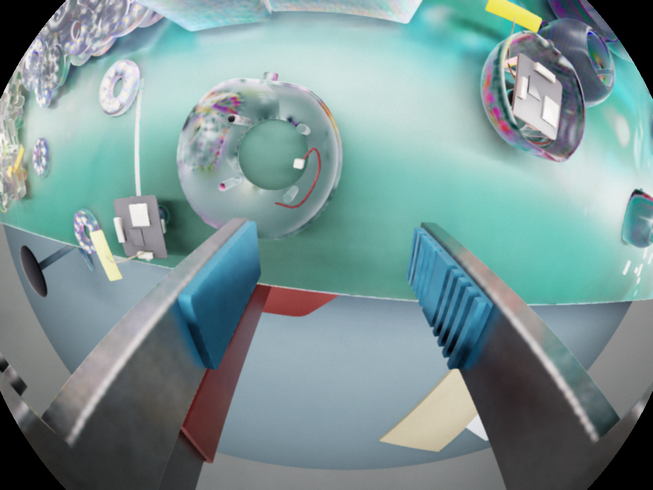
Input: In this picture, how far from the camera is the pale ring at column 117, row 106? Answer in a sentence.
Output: Its depth is about 10.3 cm.
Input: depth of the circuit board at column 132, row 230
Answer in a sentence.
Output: That's 11.4 cm.
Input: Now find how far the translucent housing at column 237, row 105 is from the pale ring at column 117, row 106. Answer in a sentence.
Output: It comes to 9.9 cm.
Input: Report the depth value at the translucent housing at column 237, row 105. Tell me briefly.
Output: About 10.2 cm.
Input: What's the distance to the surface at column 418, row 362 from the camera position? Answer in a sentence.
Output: Its depth is about 130.2 cm.
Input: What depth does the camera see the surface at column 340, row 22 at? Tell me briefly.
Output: 9.5 cm from the camera.
